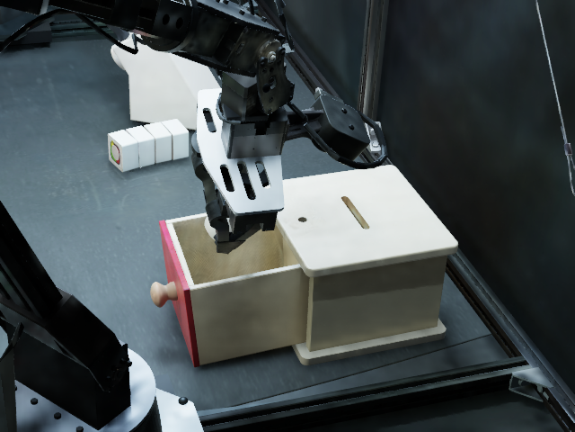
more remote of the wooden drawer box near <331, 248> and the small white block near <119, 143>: The small white block
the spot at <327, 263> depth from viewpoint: 3.0 ft
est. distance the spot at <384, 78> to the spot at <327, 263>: 1.3 ft
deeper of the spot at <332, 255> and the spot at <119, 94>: The spot at <119, 94>
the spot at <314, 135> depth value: 2.8 ft
